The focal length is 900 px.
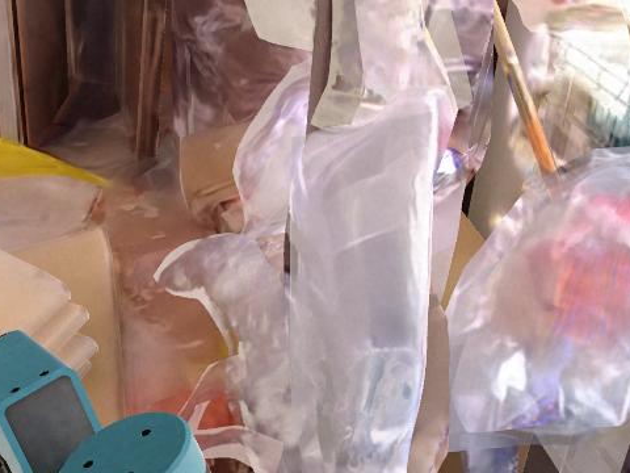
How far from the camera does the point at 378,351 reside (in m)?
0.59

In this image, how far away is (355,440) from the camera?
0.60m

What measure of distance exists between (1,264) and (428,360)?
0.34 meters

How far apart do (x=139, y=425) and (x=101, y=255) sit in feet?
1.66

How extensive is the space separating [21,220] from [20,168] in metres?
0.15

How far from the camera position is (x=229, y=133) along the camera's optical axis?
1.12 meters

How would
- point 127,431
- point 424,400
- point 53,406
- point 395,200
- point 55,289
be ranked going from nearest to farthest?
point 127,431 < point 53,406 < point 395,200 < point 424,400 < point 55,289

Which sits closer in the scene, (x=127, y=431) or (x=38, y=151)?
(x=127, y=431)

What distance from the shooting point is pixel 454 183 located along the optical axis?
85.3 cm

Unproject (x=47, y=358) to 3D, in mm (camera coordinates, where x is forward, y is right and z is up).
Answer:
(490, -146, -66)

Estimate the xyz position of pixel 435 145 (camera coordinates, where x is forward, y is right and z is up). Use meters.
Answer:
(0.573, 0.076, 0.057)

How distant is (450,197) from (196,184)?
33.7cm

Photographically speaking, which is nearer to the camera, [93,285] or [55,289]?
[55,289]

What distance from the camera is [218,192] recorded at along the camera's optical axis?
1024 millimetres

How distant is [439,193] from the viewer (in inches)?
33.28

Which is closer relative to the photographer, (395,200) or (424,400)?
(395,200)

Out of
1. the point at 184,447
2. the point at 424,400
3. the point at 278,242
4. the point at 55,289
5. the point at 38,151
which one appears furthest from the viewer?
the point at 38,151

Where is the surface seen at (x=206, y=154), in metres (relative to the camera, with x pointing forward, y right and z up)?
(1.087, -0.131, 0.099)

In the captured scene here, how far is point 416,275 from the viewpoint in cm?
57.8

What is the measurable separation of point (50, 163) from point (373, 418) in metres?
0.70

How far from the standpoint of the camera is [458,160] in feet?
2.86

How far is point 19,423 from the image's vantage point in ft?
1.53

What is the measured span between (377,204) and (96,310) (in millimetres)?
337
